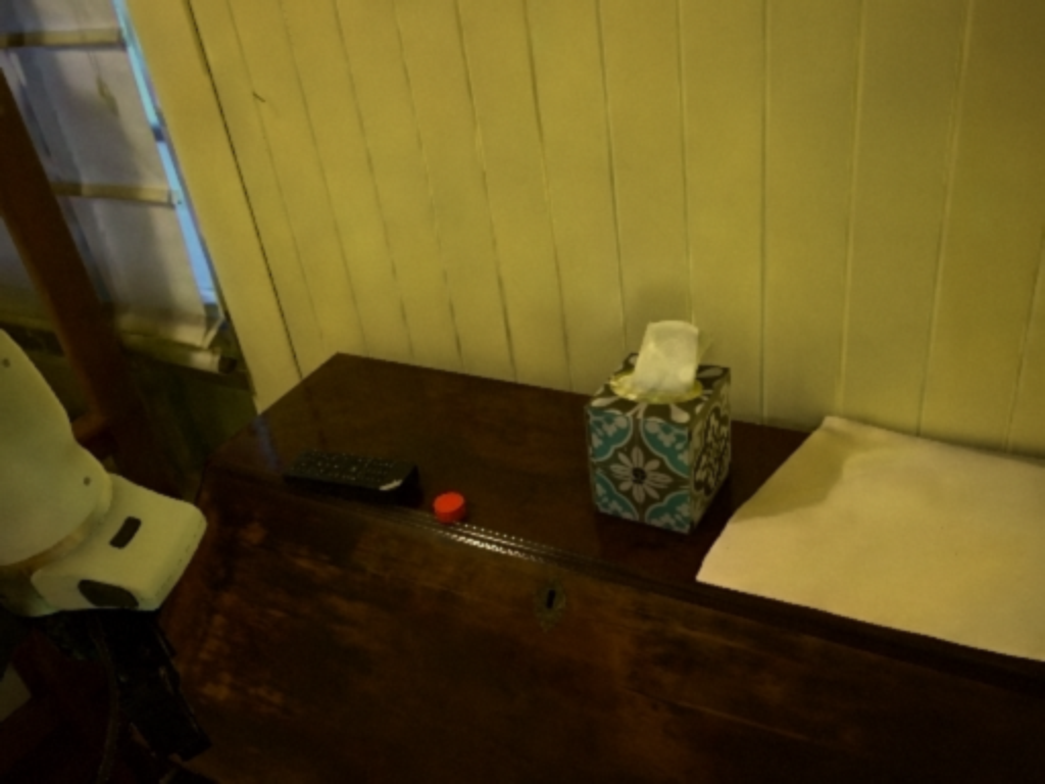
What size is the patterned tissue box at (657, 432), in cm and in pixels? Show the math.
True size ~ 20.4 cm
Opposite edges: (657, 322), (657, 526)
Size in pixels = 526 - 322 = 204 px
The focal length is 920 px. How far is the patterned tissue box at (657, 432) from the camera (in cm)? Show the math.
Distance from the camera = focal length * true size / size in pixels = 920 * 20.4 / 204 = 92.0 cm
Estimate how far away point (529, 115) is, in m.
1.010
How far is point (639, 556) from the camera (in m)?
0.894
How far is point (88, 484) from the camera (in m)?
0.516
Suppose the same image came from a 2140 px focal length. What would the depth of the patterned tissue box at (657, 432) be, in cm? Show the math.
Distance from the camera = focal length * true size / size in pixels = 2140 * 20.4 / 204 = 214.0 cm
